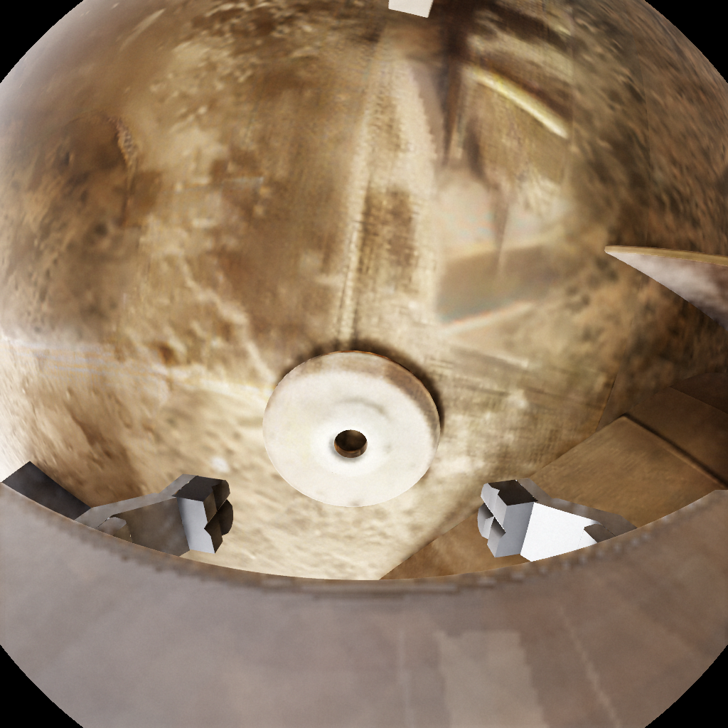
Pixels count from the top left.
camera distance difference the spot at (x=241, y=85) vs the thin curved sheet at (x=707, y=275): 2.3 centimeters.
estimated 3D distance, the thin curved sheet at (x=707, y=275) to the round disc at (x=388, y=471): 14.9 centimeters.
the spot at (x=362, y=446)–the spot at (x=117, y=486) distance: 15.1 centimeters.
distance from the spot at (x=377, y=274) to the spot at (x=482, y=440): 8.1 centimeters.
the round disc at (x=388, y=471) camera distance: 12.6 centimeters.
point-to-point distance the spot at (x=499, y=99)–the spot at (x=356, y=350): 11.8 centimeters.
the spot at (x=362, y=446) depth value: 12.5 centimeters.
